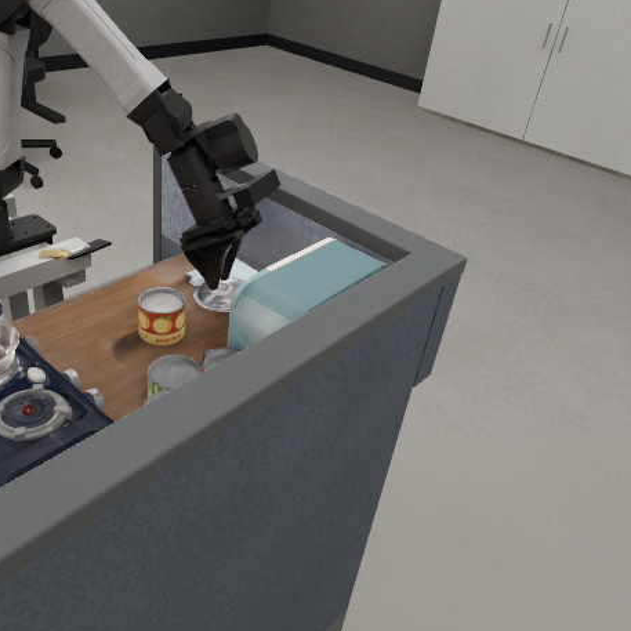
**Question:** Looking at this photo, what's the depth of the point at column 207, row 224?
**Answer:** 89.6 cm.

**Question:** What's the depth of the point at column 195, row 366 in this frame?
**Answer:** 77.5 cm.

**Question:** What's the range from the camera to the point at column 75, row 303?
**Answer:** 92.5 cm.

**Question:** Depth order question: does the point at column 280, row 264 come after the point at column 227, row 315 going away from the camera?
**Answer:** Nope.

**Question:** Any idea how far the point at column 207, row 224 is from the point at column 177, row 304?
**Answer:** 12.1 cm.

**Question:** From this vantage point, how far off is the point at column 177, row 304?
**Answer:** 87.8 cm.

**Question:** i need the depth for the point at column 124, row 98
**Answer:** 82.4 cm.

